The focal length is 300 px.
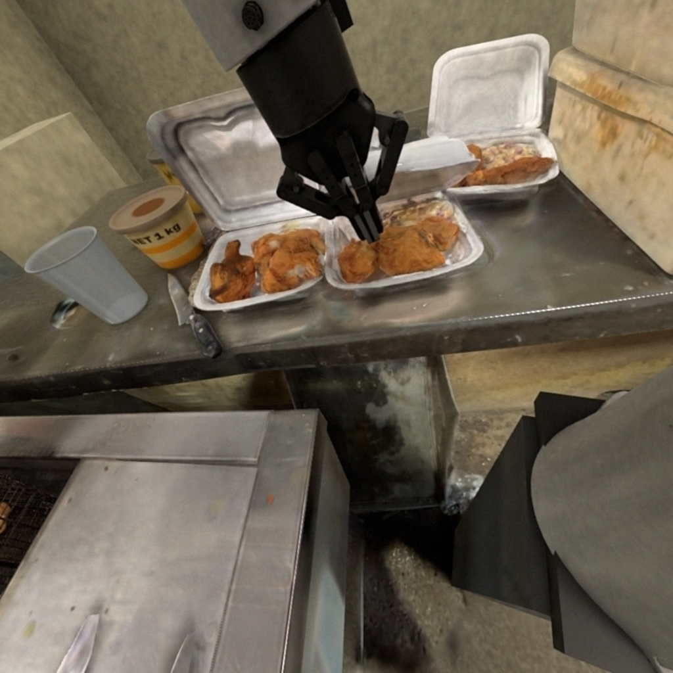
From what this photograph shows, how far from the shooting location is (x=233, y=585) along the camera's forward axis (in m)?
0.245

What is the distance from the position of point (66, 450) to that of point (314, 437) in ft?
1.046

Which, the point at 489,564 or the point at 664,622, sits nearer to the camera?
the point at 664,622

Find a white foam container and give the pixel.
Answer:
(472, 98)

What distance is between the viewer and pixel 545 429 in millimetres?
245

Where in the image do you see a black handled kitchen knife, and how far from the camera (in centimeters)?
(208, 344), 40.1 centimeters

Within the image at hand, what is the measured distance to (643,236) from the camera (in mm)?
344

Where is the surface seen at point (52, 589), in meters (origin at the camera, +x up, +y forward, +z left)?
(-0.235, 0.278, 0.263)

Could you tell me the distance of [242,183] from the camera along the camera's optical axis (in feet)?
1.532

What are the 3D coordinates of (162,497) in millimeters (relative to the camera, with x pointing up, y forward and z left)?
(-168, 312, 182)

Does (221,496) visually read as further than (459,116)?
No

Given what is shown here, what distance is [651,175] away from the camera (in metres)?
0.320

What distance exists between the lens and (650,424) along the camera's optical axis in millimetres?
130

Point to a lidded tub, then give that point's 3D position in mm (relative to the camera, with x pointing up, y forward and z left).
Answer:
(165, 249), at (157, 539, 307)

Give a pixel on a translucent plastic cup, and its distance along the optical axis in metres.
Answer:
[112, 297], 0.470 metres

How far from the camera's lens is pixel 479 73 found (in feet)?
1.956

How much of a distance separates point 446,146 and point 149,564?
49.5 centimetres

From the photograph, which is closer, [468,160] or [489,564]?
[468,160]

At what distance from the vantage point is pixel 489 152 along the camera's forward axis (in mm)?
520

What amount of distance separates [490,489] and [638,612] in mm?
252

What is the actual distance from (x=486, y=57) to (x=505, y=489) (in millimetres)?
754
